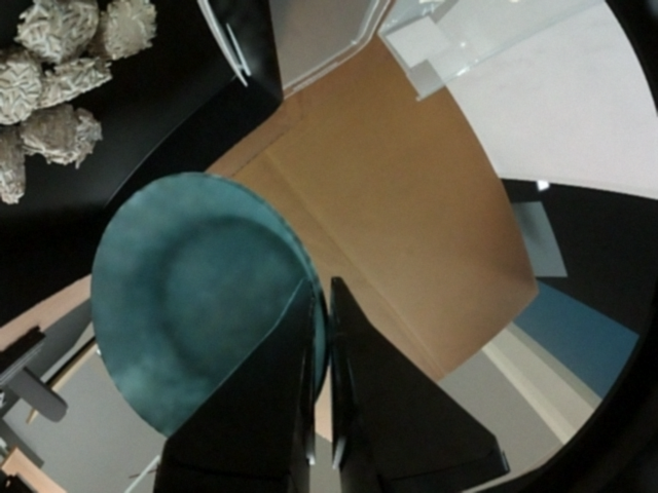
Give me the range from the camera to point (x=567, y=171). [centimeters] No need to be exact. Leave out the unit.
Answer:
35
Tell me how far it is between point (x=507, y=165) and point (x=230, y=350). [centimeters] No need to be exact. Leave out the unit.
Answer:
63
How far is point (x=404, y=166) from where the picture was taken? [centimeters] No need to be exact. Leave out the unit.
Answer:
56
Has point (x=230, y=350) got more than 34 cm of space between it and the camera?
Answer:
Nope.
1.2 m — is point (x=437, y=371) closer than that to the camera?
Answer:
Yep.
